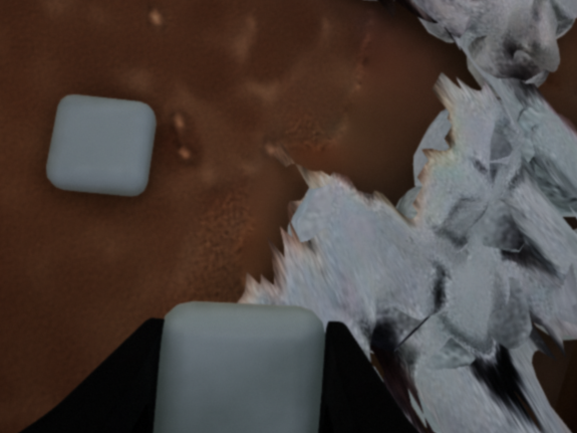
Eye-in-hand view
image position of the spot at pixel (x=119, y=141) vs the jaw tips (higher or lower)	Higher.
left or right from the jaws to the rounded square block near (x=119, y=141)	Left.
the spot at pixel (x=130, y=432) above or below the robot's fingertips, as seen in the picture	Below.
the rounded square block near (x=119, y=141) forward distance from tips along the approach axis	8.5 centimetres.
